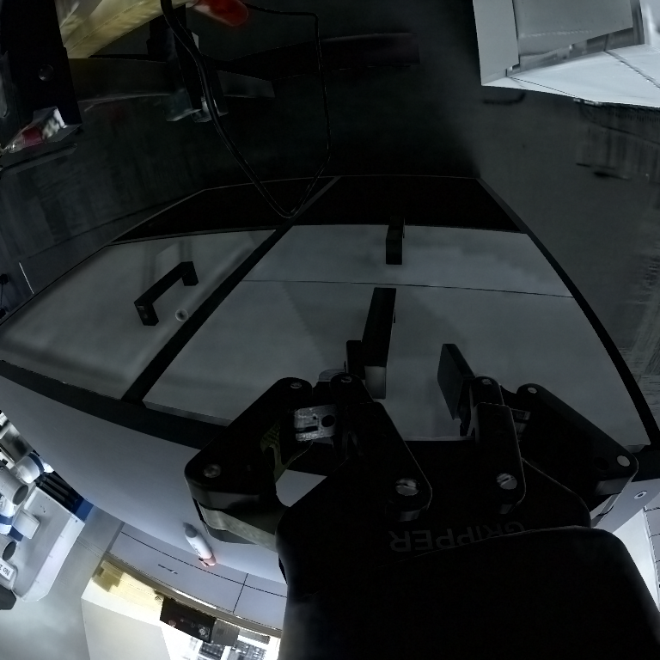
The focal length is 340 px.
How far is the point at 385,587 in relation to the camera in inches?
1.39

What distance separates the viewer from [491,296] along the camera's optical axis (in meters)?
0.26

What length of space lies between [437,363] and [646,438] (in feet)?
0.48

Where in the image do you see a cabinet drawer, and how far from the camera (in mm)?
[369, 249], 357 mm

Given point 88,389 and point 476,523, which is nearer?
point 476,523

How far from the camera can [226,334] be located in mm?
249

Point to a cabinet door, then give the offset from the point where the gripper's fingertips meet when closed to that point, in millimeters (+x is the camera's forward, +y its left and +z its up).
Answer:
(112, 339), offset (99, 238, 5)

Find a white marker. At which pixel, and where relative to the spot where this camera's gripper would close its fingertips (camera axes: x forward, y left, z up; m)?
(201, 548), offset (0.139, 0.182, -0.234)

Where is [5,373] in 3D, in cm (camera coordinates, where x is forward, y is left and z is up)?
(23.6, 34.2, -4.6)

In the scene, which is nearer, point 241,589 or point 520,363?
point 520,363

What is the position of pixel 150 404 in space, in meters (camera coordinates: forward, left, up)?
(0.196, 0.117, -0.049)

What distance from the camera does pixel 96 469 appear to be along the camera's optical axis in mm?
284

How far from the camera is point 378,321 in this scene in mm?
202

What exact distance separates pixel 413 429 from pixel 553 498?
0.325ft

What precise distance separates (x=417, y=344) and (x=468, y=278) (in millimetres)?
112

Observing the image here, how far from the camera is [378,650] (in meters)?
0.03

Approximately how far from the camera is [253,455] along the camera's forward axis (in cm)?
8.4

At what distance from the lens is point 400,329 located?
0.772 feet

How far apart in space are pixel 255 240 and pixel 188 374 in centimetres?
26.3
